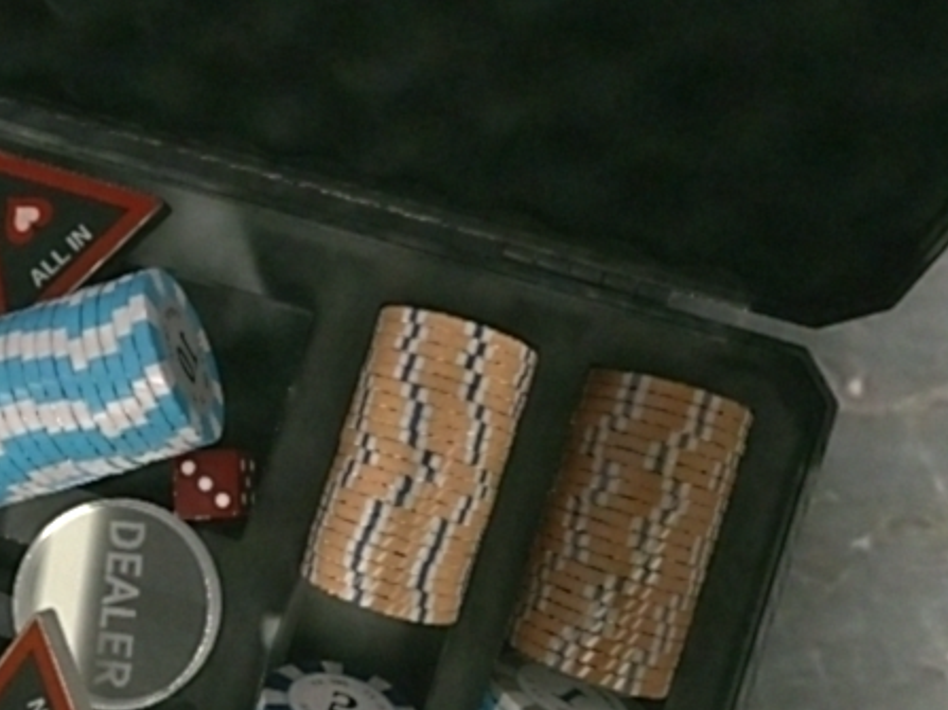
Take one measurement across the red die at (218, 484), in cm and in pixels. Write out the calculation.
Physical size ≈ 2.0 cm
Endpoints: (174, 484), (256, 484)
Apparent size = 256 − 174 = 82 px
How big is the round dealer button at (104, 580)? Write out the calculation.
Physical size ≈ 5.0 cm
Endpoints: (49, 525), (194, 671)
Apparent size = √((194 − 49)² + (671 − 525)²) = 206 px
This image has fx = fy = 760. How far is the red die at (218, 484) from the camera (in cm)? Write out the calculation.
Depth = focal length × physical size / apparent size = 760 × 2.0 / 82 = 18.5 cm
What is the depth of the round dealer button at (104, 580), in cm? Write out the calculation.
Depth = focal length × physical size / apparent size = 760 × 5.0 / 206 = 18.4 cm
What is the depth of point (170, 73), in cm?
17.7
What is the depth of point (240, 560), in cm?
18.4
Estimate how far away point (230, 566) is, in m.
0.18
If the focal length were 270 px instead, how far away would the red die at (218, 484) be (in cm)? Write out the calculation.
Depth = focal length × physical size / apparent size = 270 × 2.0 / 82 = 6.6 cm
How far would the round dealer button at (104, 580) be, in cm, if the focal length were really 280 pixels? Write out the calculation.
Depth = focal length × physical size / apparent size = 280 × 5.0 / 206 = 6.8 cm
